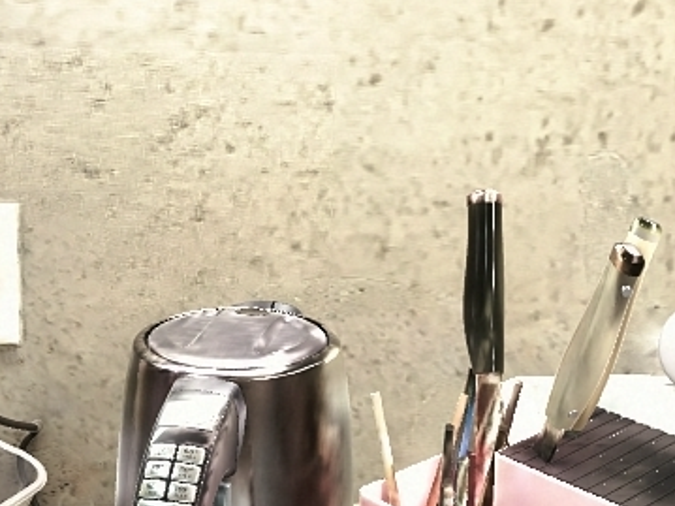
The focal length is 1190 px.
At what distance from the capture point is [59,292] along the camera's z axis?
954 millimetres

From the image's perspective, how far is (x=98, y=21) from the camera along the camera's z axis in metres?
0.901

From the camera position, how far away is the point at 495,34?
3.056 feet

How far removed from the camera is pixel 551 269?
38.97 inches

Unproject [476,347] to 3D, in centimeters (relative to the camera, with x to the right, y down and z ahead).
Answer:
(8.5, 5.7, 72.6)

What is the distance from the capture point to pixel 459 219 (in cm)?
97.0

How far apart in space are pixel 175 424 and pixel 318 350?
0.107m

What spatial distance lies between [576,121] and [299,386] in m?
0.396

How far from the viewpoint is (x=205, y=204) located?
3.105 ft

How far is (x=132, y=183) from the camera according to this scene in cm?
93.6

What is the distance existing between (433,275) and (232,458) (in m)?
0.362

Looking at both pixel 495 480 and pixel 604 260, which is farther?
pixel 604 260

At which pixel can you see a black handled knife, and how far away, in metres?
(486, 350), 0.721 metres

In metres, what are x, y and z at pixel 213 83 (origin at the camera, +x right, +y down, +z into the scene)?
(-0.095, -0.131, 0.921)

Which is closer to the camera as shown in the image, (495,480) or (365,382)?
(495,480)

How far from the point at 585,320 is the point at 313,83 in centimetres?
43.1

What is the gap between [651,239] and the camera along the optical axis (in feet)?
1.901

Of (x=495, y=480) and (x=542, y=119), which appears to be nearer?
(x=495, y=480)
